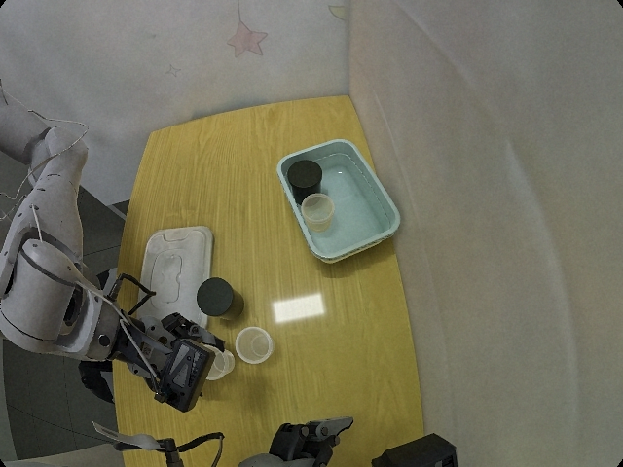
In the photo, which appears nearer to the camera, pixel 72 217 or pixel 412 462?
pixel 412 462

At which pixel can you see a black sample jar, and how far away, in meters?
[213, 300], 0.380 meters

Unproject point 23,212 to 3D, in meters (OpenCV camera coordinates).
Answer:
(-0.314, -0.023, 0.165)

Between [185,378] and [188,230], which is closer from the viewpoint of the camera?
[185,378]

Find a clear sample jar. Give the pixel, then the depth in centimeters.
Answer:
[258, 348], 36.3 centimeters

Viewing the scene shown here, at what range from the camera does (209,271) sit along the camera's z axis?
467 mm

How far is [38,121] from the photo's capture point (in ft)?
0.84

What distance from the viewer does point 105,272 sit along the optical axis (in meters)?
0.93

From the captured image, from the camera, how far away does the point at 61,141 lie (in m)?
0.28

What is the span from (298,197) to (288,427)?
1.291 ft

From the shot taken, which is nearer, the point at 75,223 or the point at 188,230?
the point at 75,223

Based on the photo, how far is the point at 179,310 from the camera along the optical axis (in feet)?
1.43

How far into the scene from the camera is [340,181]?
537mm

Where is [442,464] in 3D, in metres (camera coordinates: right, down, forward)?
(0.059, 0.105, 0.077)

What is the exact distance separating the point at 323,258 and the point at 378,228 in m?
0.15

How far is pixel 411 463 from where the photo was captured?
78 millimetres

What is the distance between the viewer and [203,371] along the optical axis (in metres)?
0.20

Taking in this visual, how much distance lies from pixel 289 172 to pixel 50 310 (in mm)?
413

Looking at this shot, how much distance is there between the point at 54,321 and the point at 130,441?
178mm
